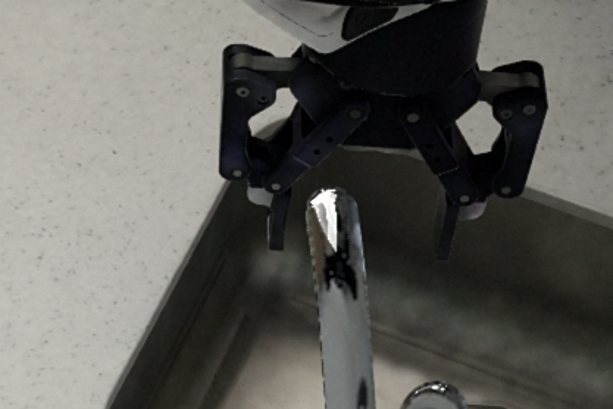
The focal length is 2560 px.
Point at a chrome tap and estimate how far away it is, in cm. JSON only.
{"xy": [343, 271], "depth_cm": 122.6}
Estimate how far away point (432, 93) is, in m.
1.10
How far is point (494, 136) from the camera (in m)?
1.45
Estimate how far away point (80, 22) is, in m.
1.48
